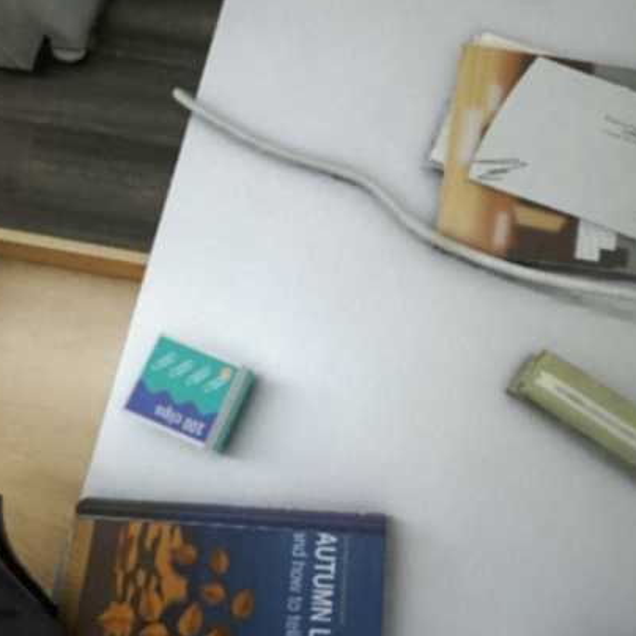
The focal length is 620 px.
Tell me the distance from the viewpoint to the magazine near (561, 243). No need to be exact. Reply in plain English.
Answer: Looks like 54 cm.
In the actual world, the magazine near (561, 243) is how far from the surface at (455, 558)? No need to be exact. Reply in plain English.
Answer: Close to 28 cm.
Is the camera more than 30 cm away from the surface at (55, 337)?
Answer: Yes
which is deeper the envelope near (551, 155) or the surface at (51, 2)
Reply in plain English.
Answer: The surface at (51, 2) lies farther out.
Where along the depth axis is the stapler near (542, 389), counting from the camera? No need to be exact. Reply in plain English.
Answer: It's 48 cm away.
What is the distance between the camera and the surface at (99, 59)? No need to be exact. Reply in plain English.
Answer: Estimated at 166 cm.
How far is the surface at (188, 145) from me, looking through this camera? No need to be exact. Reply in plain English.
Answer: It's about 61 cm away.
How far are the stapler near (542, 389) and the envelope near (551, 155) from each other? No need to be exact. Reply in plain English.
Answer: Somewhere around 22 cm.
